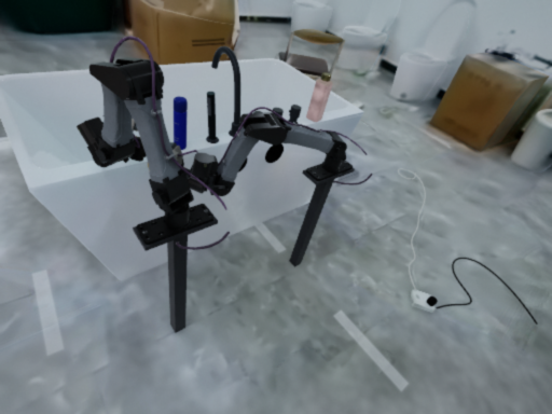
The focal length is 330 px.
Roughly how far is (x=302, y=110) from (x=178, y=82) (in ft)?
2.32

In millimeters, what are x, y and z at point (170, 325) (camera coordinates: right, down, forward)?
(-406, 456, 1269)

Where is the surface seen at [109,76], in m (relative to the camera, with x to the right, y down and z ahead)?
(-0.341, -0.268, 0.674)

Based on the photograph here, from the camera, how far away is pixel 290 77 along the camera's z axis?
6.578 feet

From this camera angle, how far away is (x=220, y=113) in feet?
6.47

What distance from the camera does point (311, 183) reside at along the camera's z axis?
1.85m

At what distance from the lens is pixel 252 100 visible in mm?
2085

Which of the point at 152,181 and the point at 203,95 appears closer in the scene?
the point at 152,181

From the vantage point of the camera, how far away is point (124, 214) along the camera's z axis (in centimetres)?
115.6

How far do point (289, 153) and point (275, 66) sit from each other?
2.693 ft

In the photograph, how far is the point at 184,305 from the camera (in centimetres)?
116.5

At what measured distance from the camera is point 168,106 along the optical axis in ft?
5.75

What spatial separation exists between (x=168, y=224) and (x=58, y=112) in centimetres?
100.6

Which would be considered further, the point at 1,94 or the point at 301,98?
the point at 301,98

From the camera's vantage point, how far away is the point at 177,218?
84.6cm

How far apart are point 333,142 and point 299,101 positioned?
0.94 metres

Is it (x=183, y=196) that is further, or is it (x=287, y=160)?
(x=287, y=160)
